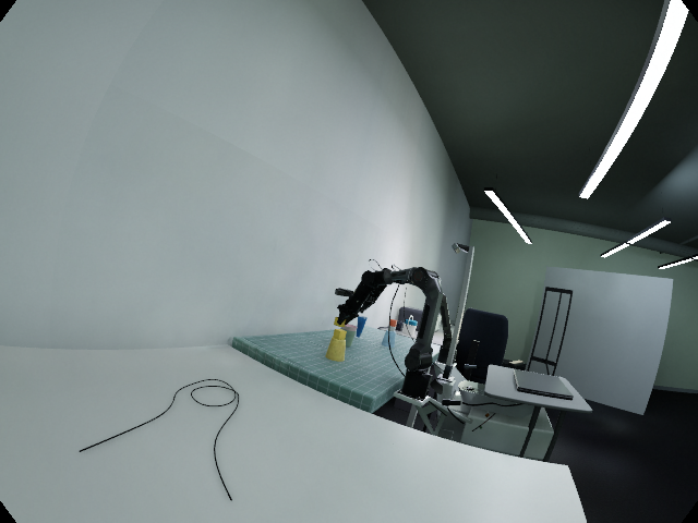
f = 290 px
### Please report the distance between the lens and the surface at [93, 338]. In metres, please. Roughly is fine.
The distance between the lens and the surface at [93, 338] is 0.59 meters.

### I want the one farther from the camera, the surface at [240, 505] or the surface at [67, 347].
Comparing how far the surface at [240, 505] and the surface at [67, 347] are from the camera, the farther is the surface at [67, 347].

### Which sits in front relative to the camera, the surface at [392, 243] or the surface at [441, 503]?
Of the surface at [392, 243] and the surface at [441, 503], the lower depth value goes to the surface at [441, 503].

